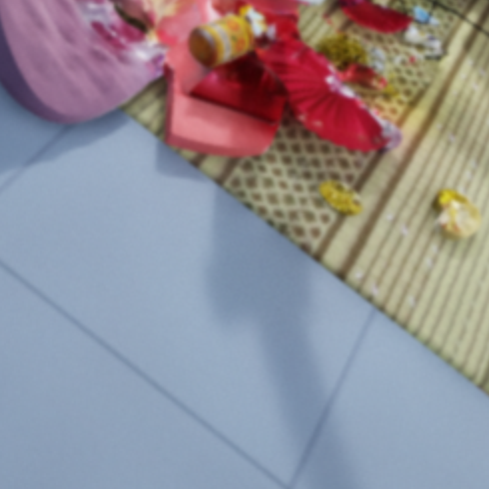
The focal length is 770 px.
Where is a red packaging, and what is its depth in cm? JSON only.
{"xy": [244, 84], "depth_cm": 118.0}
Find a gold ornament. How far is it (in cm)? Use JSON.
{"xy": [460, 206], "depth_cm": 123.2}
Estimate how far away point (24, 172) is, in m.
1.02
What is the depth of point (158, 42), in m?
1.20
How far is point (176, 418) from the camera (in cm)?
89.4
